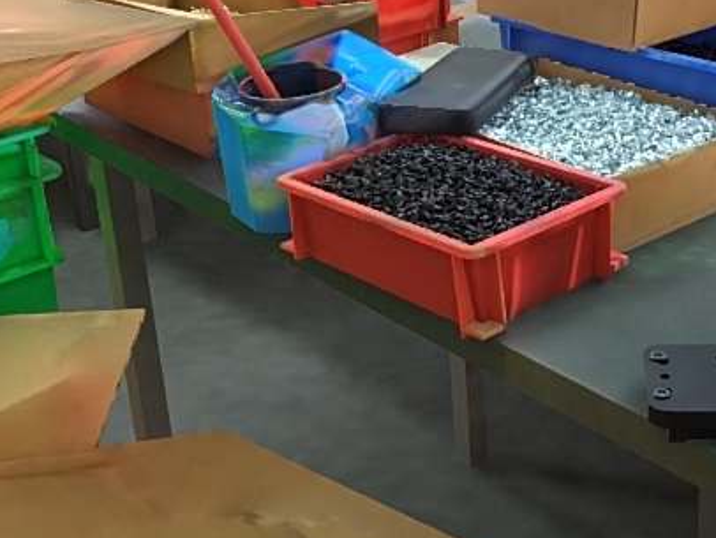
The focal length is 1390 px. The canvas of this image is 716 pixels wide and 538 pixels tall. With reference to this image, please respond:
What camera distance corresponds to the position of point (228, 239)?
288.7 centimetres

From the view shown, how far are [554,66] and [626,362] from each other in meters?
0.392

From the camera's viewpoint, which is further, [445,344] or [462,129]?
[462,129]

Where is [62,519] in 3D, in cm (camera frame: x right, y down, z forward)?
(-18.7, 15.8, 87.9)

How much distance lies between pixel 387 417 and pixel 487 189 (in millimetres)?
1353

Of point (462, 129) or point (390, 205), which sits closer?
point (390, 205)

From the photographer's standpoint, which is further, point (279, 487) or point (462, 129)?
point (462, 129)

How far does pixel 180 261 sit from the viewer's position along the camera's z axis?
2.800 m

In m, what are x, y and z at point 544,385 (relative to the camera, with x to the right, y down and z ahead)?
(0.105, 0.066, 0.794)

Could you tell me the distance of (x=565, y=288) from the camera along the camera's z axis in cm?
86.8

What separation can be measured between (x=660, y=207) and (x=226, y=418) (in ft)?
4.577

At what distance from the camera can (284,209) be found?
977mm

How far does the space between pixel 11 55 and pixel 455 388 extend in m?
1.112

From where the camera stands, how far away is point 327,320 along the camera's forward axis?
2.517 metres

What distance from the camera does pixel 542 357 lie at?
0.797 metres

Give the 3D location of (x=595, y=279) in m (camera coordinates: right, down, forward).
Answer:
(0.149, 0.007, 0.883)

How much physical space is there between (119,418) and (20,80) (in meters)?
1.278

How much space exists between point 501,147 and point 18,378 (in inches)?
15.07

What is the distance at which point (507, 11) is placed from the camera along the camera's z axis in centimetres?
113.7

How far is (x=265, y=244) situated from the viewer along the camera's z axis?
1.020 meters

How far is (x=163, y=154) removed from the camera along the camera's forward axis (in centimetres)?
115.9
